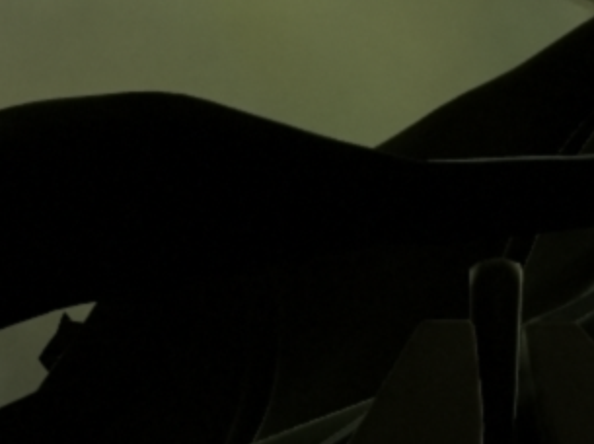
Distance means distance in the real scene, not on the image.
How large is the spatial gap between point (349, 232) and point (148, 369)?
20.1cm

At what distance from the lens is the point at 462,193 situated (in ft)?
0.876

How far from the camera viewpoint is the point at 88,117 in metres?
0.196

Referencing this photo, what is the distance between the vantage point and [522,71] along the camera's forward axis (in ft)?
1.545

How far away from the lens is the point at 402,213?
26.3cm

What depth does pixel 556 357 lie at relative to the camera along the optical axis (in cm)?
9.0

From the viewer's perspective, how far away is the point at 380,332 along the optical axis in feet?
1.275

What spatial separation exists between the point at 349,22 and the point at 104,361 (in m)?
0.441

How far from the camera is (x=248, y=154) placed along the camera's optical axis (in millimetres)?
227

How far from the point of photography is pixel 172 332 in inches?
18.29

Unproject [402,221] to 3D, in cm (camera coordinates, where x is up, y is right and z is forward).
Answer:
(0.0, 2.2, 26.9)

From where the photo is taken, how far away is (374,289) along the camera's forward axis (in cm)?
41.3

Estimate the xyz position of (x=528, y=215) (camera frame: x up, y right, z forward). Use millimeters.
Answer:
(1, 54, 295)

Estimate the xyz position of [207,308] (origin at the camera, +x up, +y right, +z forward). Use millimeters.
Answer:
(-31, -32, 464)
